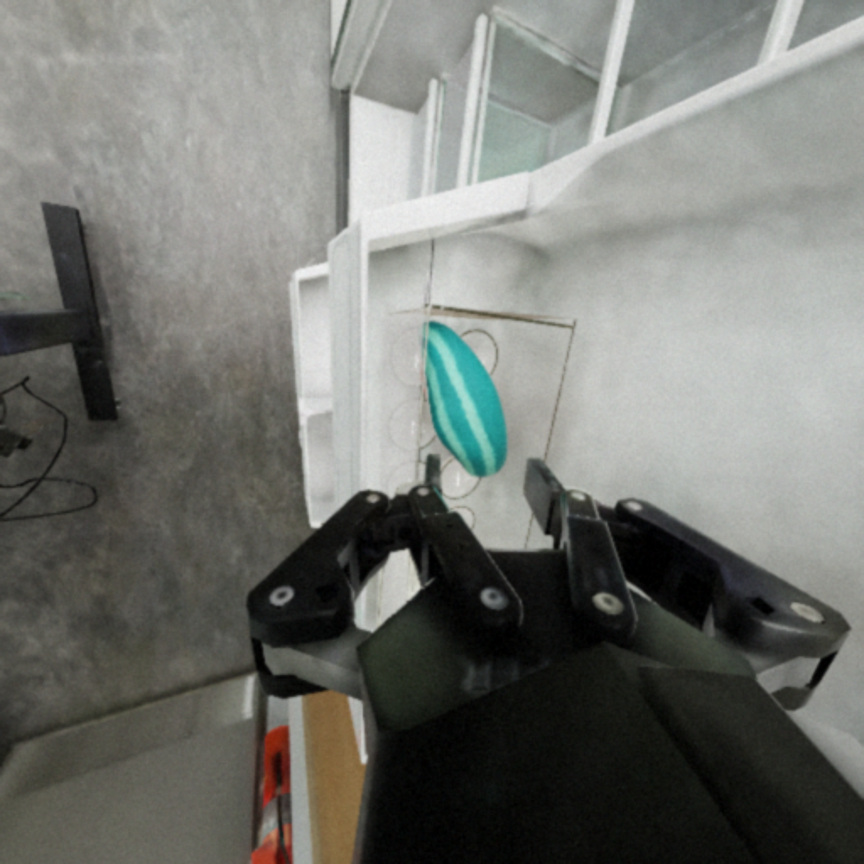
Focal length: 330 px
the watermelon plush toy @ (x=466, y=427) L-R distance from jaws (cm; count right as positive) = -0.4
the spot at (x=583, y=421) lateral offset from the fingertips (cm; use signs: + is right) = 8.9
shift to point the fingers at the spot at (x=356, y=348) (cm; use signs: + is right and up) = (-6.3, 6.2)
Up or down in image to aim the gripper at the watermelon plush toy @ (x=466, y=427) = up
